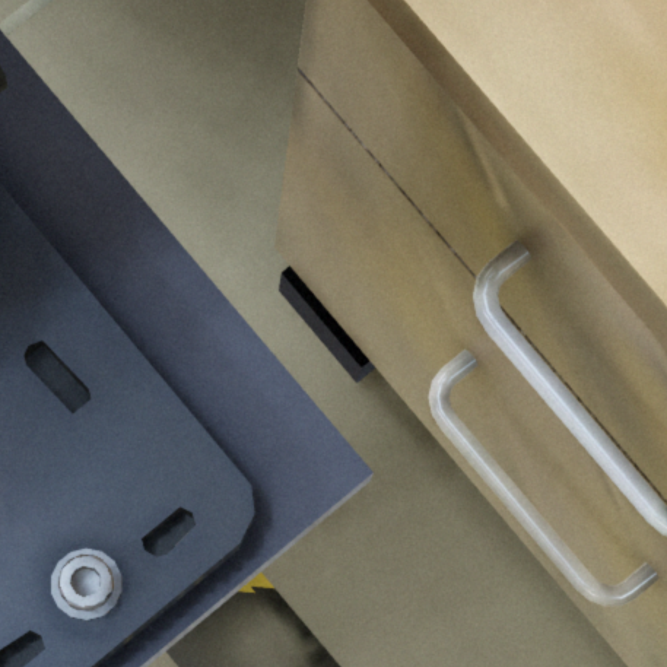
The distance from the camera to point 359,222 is 119.7 cm.
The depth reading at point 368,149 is 110.0 cm.
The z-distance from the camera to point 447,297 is 115.7 cm.
